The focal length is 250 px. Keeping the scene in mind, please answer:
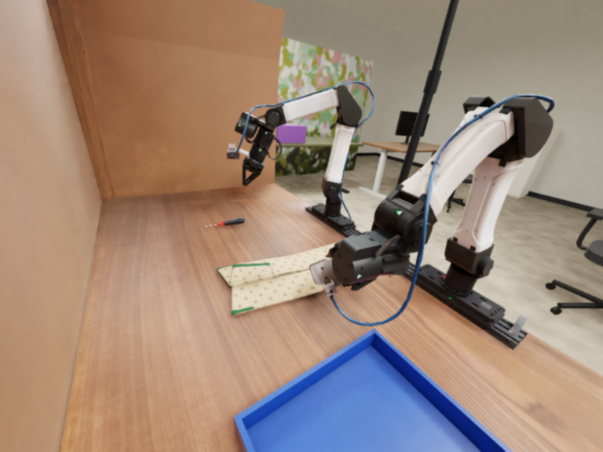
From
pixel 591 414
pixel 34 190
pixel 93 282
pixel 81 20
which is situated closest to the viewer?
pixel 34 190

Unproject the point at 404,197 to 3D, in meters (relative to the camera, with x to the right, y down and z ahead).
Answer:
(0.171, -0.047, 0.410)

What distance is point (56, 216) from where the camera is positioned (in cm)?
45.5

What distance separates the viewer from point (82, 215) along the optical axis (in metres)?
0.644

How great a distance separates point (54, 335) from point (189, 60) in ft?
3.399

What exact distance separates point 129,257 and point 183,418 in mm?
484

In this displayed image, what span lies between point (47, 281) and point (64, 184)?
29.2 centimetres

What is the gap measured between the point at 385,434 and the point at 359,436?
39mm

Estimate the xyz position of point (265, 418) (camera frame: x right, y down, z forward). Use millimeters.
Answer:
(-52, 279, 359)

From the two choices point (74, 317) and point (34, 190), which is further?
point (74, 317)

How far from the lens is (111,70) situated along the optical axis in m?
0.882

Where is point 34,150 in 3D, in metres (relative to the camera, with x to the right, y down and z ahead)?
(-0.446, -0.127, 0.415)

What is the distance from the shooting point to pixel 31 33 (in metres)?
0.528

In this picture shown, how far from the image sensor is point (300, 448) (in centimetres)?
33.2

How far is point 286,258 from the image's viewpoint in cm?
72.8

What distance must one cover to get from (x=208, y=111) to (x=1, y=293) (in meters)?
1.022

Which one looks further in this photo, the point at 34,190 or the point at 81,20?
the point at 81,20

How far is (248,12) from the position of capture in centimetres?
100.4

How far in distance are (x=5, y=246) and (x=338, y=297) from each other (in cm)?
56.2

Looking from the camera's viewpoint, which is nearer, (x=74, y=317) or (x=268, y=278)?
(x=74, y=317)

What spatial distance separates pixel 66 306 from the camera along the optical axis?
1.364ft

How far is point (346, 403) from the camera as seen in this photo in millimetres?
387

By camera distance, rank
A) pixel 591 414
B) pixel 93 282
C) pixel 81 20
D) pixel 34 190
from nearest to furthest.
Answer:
1. pixel 34 190
2. pixel 591 414
3. pixel 93 282
4. pixel 81 20
